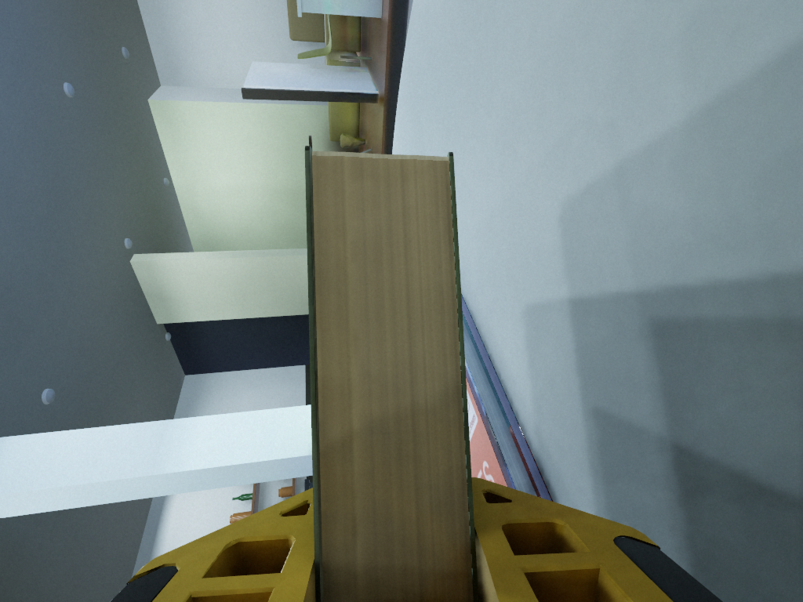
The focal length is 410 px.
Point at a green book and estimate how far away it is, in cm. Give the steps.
Location: (415, 386)
Opposite edges: (310, 375), (465, 372)
Apparent span = sqrt((465 - 310)^2 + (375 - 372)^2) = 155 px
Actual span ≈ 2.4 cm
Distance = focal length * actual span / apparent span = 410 * 2.4 / 155 = 6.3 cm
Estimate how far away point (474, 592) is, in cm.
6.3
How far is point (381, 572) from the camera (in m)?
0.061
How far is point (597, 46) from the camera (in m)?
0.180
